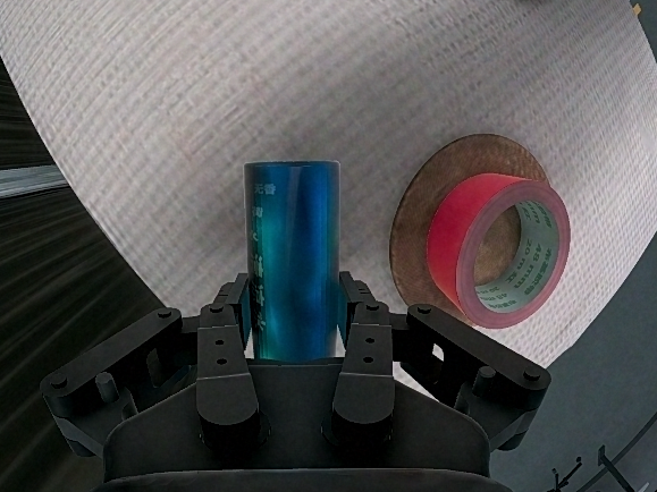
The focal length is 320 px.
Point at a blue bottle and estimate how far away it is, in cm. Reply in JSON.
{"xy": [295, 262], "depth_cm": 11.6}
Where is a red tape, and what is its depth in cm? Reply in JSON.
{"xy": [448, 244], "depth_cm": 17.8}
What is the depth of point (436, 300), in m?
0.22
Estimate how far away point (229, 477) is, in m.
0.02
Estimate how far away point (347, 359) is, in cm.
7.1
